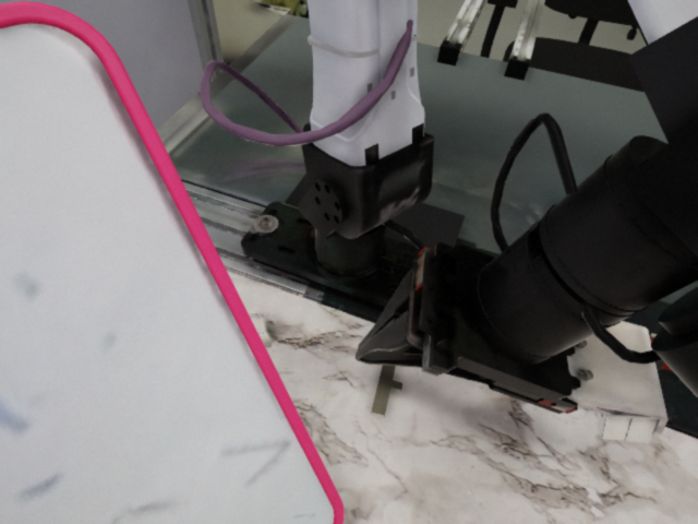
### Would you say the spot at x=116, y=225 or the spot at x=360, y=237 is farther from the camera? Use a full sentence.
Checking the spot at x=116, y=225 against the spot at x=360, y=237, the farther from the camera turns out to be the spot at x=360, y=237.

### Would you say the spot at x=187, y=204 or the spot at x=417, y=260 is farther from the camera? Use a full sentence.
Checking the spot at x=187, y=204 against the spot at x=417, y=260, the farther from the camera turns out to be the spot at x=417, y=260.

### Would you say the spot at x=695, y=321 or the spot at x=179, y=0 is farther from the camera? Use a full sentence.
Checking the spot at x=695, y=321 against the spot at x=179, y=0, the farther from the camera turns out to be the spot at x=179, y=0.

